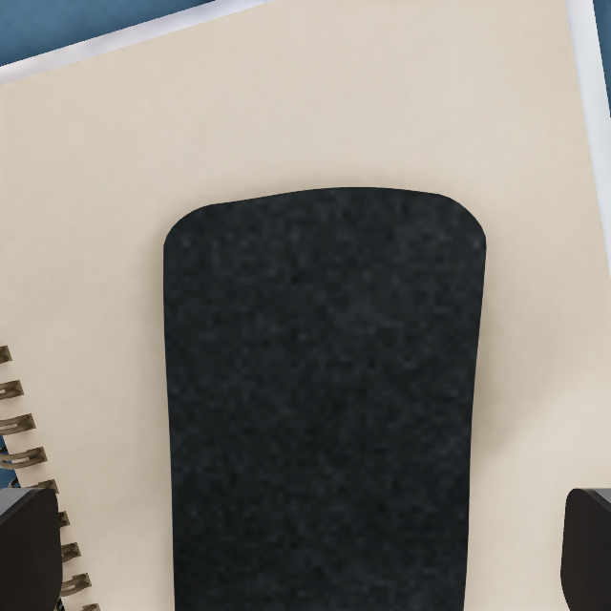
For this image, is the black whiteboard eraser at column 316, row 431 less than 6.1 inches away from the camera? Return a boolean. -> True
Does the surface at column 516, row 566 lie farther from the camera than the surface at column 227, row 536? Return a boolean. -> True
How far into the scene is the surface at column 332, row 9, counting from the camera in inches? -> Approximately 3.5 inches.
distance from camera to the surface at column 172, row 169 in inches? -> It's roughly 3.7 inches from the lens.
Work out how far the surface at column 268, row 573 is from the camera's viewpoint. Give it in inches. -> Looks like 3.1 inches.
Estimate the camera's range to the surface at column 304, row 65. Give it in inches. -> 3.6 inches from the camera.
